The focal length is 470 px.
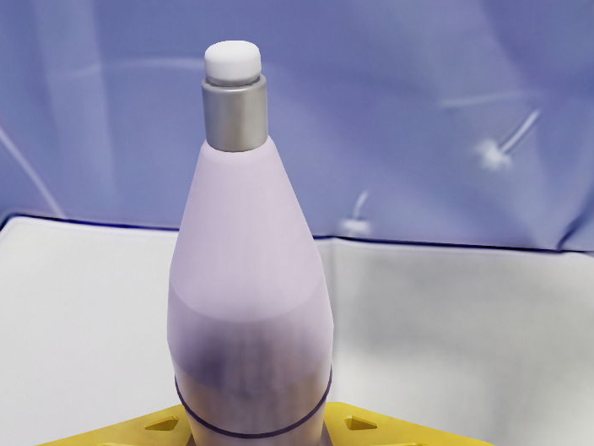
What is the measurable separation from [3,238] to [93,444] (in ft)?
0.709

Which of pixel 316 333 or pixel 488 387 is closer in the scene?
pixel 316 333

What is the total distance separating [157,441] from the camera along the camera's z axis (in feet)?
0.227

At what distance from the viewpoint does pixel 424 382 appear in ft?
0.574

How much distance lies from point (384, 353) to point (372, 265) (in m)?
0.053

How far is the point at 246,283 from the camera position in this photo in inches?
1.76

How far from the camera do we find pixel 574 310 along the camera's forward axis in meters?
0.204

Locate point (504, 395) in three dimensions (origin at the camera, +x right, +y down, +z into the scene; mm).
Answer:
(83, 68, 169)

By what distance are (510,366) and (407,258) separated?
0.077m

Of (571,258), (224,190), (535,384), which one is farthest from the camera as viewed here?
(571,258)

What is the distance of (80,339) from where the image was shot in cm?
18.3

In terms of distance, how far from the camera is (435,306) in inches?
8.17

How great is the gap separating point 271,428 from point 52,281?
19.3 centimetres

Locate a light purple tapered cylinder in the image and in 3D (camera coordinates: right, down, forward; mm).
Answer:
(245, 438), at (-6, 27, 56)

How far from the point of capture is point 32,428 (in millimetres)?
147

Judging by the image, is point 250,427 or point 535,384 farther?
point 535,384

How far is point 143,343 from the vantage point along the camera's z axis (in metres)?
0.185

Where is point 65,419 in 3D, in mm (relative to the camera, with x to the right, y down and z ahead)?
(-86, 74, 152)
